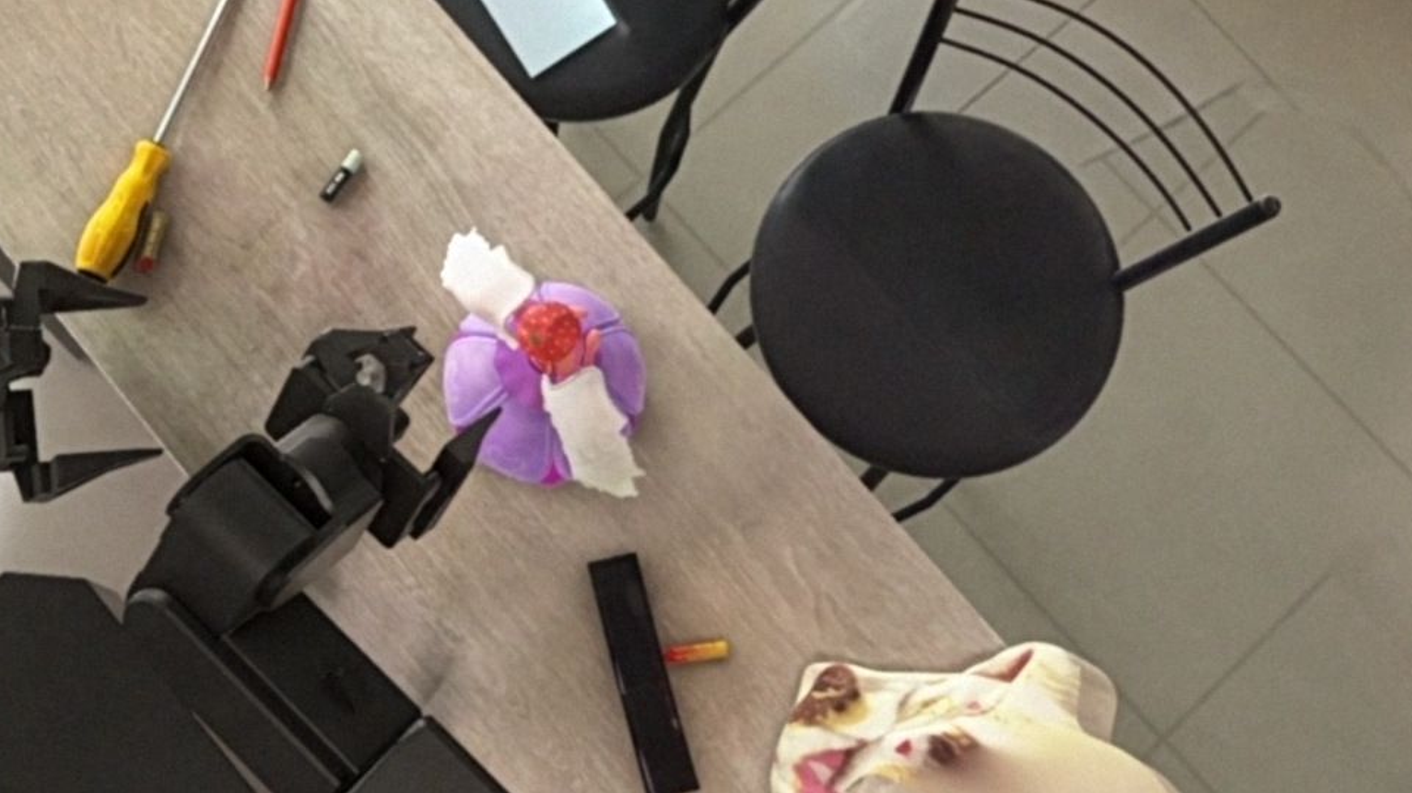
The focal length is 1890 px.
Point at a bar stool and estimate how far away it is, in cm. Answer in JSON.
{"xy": [951, 251], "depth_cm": 169.9}
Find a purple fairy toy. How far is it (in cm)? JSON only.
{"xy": [585, 370], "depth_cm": 116.5}
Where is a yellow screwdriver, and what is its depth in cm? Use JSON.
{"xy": [100, 235], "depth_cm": 132.5}
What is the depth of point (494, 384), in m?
1.254
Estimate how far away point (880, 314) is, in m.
1.686
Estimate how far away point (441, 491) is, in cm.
103.9
